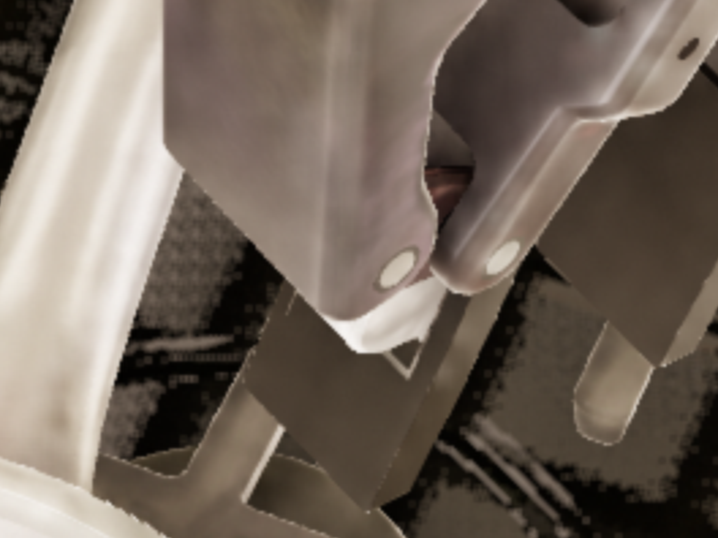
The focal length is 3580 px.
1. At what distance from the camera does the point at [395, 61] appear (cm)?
31.1 cm.
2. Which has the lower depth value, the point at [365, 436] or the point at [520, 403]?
The point at [365, 436].
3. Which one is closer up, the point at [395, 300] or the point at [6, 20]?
The point at [395, 300].
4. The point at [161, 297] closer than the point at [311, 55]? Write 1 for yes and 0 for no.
0
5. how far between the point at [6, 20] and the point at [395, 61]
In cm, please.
39.6 cm.
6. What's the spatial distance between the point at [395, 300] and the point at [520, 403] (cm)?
29.1 cm.
